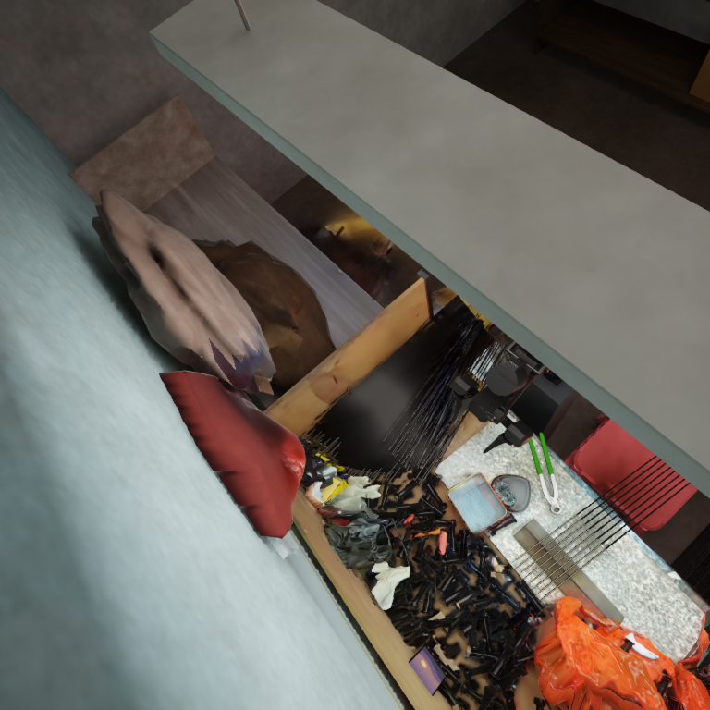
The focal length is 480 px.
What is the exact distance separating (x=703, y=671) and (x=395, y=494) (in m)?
0.74

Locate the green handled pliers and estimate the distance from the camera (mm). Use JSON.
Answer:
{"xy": [551, 499], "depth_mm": 1178}

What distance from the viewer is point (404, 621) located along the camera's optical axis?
1.15 meters

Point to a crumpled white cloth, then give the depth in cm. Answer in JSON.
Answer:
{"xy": [377, 581], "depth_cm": 114.1}

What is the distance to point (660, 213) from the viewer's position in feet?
1.16

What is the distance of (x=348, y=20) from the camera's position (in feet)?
1.71

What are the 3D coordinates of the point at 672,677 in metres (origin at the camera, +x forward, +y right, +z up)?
(1.009, 0.671, -0.681)

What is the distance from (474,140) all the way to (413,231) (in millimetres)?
106

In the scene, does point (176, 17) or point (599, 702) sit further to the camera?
point (599, 702)

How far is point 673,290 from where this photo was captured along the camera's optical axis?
1.074 feet

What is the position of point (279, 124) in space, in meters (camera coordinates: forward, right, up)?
(0.477, -0.075, 0.230)

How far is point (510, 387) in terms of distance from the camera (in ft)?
2.79

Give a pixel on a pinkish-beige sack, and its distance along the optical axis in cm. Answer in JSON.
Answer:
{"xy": [181, 285], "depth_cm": 95.7}

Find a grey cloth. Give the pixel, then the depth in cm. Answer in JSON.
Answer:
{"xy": [358, 551], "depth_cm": 114.3}

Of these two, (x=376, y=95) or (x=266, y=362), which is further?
(x=266, y=362)

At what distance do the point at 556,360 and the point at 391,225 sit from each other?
171 mm

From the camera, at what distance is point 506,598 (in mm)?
1119

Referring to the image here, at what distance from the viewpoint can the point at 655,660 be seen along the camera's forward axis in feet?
3.36

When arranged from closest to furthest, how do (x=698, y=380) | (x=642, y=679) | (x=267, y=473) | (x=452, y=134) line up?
(x=698, y=380)
(x=452, y=134)
(x=267, y=473)
(x=642, y=679)

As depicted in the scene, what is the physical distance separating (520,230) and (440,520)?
0.99m

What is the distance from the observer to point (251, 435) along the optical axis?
89.8 cm
